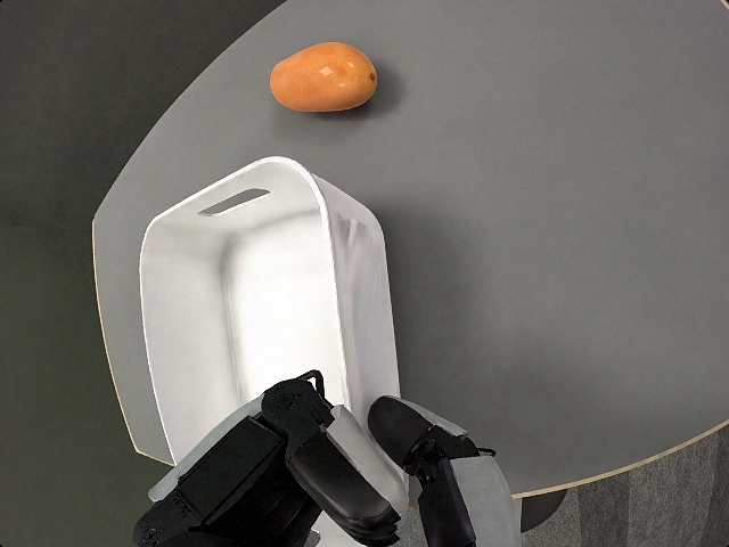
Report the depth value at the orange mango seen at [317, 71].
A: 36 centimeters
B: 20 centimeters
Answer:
B
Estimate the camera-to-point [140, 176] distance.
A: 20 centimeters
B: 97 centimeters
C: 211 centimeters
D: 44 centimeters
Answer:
D
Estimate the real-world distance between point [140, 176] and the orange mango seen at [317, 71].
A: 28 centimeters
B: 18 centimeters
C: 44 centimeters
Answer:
C
